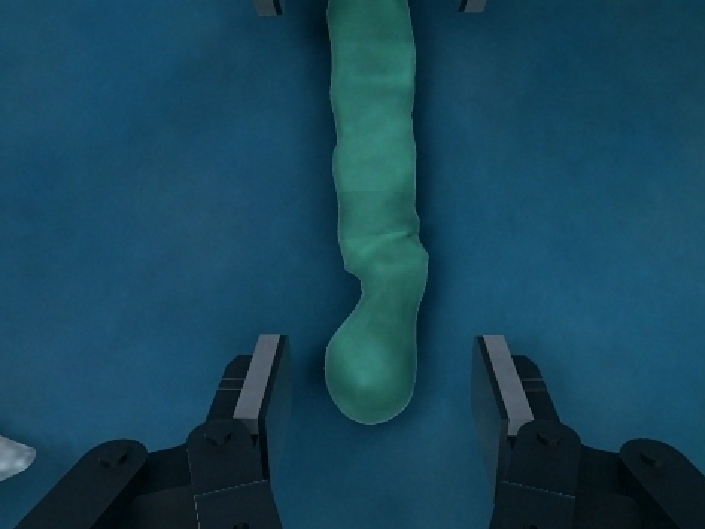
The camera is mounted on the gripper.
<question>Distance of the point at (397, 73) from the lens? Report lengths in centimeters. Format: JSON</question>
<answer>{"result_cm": 19.2}</answer>
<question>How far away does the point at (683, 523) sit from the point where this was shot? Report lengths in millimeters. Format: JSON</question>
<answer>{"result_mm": 114}</answer>
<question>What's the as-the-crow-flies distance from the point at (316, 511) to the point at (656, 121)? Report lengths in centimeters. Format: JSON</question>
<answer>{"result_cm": 14.9}</answer>
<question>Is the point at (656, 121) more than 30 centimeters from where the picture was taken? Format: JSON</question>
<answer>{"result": false}</answer>
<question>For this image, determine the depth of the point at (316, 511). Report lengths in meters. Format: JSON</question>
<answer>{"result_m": 0.199}</answer>
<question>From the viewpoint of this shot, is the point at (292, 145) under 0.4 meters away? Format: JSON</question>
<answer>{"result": true}</answer>
